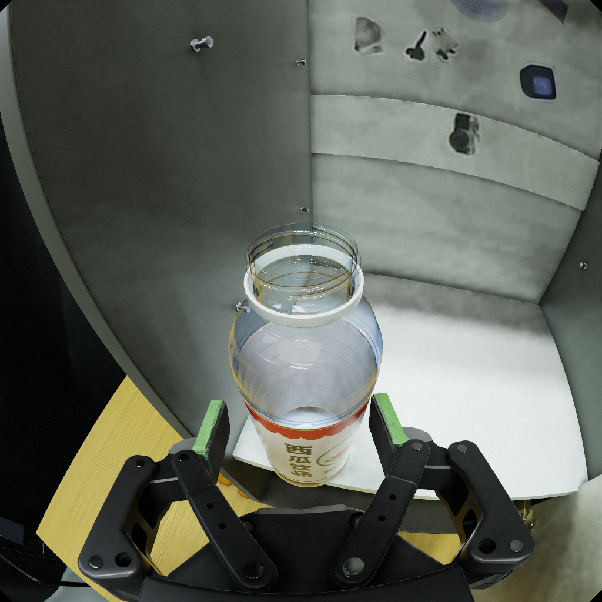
horizontal and vertical TCP correction for pixel column 239, row 411:
4.9 cm left, then 5.6 cm down
claw tip to pixel column 237, row 256 distance:
10.0 cm
forward end effector travel left to pixel column 298, row 77:
14.2 cm
forward distance from the fingertips along the tool axis to pixel column 239, row 411:
6.2 cm
